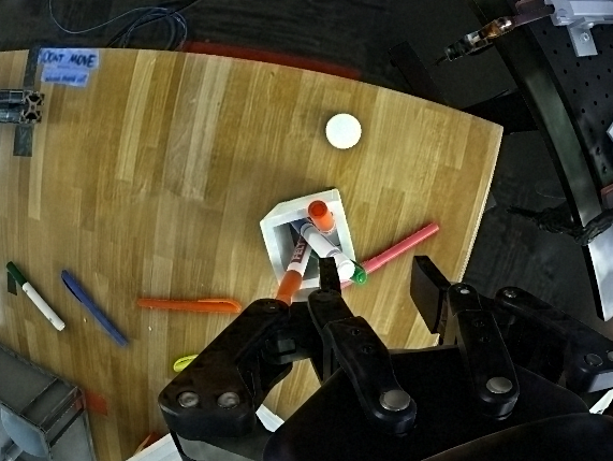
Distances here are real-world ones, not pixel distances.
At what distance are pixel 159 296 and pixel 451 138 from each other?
0.391 m

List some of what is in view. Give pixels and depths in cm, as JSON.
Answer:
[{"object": "pink marker", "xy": [394, 249], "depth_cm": 37.3}]

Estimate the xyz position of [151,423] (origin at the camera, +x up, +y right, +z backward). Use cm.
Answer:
(-30.5, -24.4, -46.8)

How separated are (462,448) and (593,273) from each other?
1.620ft

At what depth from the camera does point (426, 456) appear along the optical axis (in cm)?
6.0

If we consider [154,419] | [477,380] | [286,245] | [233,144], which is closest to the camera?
[477,380]

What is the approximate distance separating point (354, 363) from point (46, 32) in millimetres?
1713

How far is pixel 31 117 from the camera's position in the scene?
36.7 cm

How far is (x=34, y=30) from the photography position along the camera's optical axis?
1.055 m

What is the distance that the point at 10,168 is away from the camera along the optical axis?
1.299 ft

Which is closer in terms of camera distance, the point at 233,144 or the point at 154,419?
the point at 233,144

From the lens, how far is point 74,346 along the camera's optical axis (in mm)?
449

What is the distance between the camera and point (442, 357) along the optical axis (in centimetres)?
9.1

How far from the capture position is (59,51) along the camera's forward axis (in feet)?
1.169

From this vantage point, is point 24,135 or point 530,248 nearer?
point 24,135

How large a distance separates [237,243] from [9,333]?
490 mm

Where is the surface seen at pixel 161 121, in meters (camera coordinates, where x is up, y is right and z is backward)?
(0.124, -0.165, -0.370)

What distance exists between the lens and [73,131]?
0.379 meters
